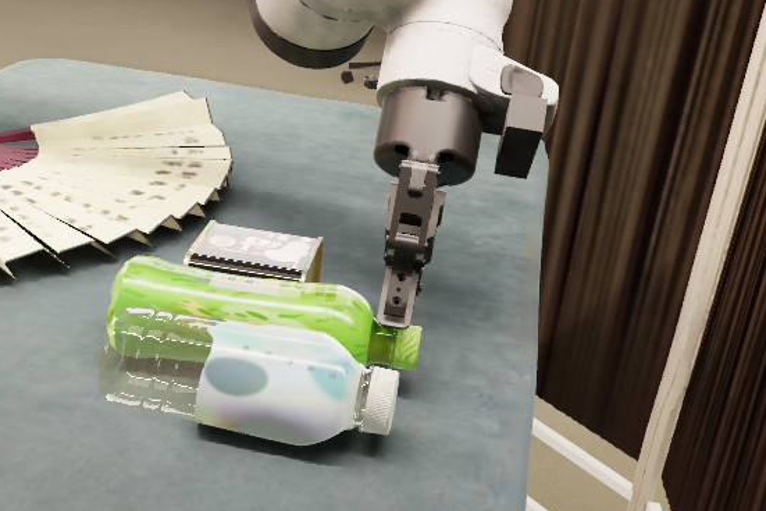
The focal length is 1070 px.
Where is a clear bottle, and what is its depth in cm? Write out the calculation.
Location: (207, 380)
Opposite edges: (100, 350), (366, 399)
Apparent size = sqrt((366 - 100)^2 + (399 - 350)^2) = 270 px
Real size ≈ 16.3 cm
Depth = focal length * real size / apparent size = 1070 * 16.3 / 270 = 64.6 cm
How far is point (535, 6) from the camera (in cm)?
162.7
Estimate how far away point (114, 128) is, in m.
1.123
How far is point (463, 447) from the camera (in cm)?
67.8
